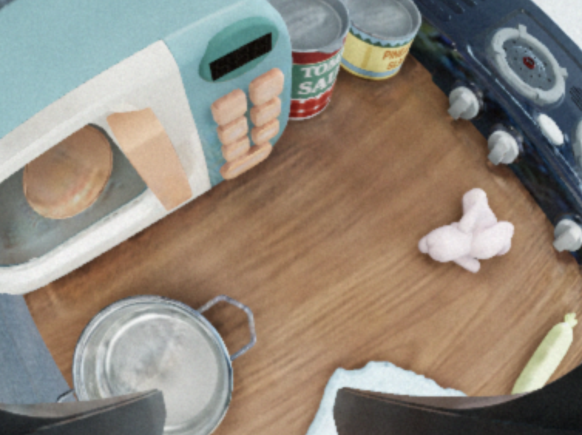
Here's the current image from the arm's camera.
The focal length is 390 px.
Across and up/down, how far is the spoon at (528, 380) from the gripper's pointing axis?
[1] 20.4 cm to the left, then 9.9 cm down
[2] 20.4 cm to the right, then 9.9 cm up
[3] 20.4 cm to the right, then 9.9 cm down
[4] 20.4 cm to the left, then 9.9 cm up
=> 3
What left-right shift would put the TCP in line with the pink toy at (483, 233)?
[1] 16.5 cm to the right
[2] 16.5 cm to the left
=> 1
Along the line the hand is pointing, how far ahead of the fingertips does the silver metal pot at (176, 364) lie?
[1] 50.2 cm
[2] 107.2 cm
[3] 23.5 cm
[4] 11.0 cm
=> 4
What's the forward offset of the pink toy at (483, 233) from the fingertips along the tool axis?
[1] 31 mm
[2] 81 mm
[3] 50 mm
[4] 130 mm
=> 4
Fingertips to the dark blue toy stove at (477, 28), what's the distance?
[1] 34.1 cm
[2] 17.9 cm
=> 1
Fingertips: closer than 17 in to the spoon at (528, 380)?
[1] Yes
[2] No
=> 1
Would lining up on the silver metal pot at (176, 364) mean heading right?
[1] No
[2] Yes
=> 1
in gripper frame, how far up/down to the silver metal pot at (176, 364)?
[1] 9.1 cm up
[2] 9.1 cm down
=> 2
